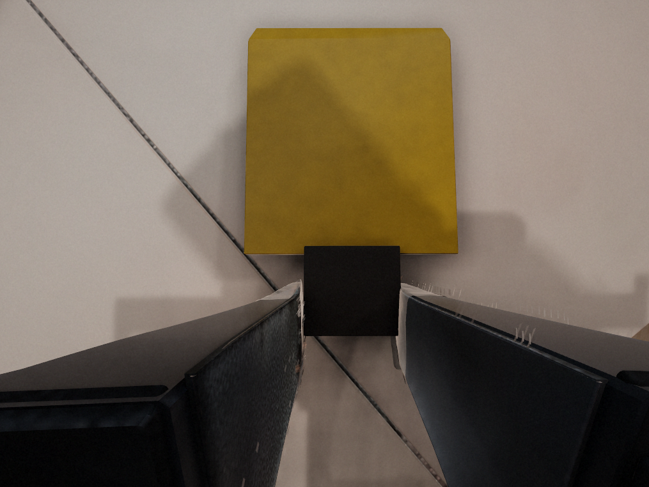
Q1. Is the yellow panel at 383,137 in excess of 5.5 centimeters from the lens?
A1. Yes.

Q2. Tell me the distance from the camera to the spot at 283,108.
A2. Approximately 10.8 centimeters.

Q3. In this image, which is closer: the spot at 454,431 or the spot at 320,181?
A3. The spot at 454,431.

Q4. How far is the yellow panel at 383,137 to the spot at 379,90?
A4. Approximately 1.4 centimeters.

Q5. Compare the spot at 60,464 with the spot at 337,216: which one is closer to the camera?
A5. The spot at 60,464.

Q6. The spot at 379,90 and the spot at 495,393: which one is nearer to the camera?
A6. The spot at 495,393.

